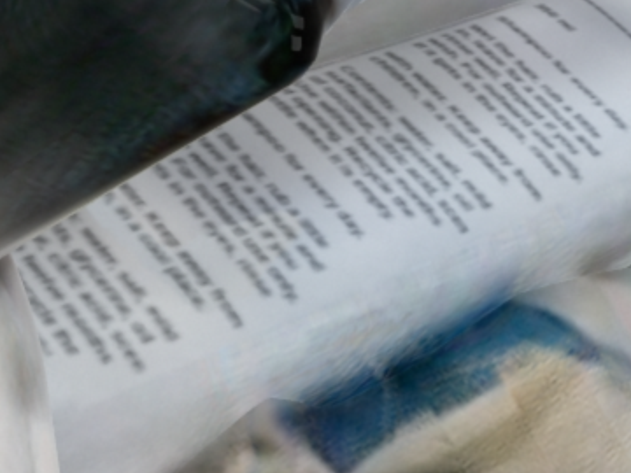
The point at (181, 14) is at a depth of 11 centimetres.
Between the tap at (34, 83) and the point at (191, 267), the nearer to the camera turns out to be the tap at (34, 83).
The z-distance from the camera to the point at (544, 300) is 34 centimetres.
